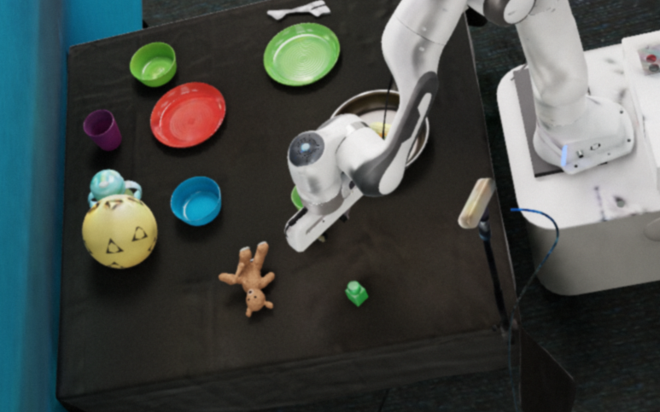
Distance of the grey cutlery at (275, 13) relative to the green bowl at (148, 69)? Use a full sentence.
In the real scene, the green bowl at (148, 69) and the grey cutlery at (275, 13) are separated by 0.35 m, point to point.

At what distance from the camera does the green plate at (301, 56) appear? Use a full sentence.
The range from the camera to the green plate at (301, 56) is 2.72 m.

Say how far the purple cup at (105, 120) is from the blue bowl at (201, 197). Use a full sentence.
As the crow flies, the purple cup at (105, 120) to the blue bowl at (201, 197) is 0.33 m.

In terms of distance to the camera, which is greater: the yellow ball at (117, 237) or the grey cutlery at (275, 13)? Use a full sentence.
Of the yellow ball at (117, 237) and the grey cutlery at (275, 13), the more distant from the viewpoint is the grey cutlery.

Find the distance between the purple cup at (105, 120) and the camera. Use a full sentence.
The purple cup at (105, 120) has a depth from the camera of 2.69 m.

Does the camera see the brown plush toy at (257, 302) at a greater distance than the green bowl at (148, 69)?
no

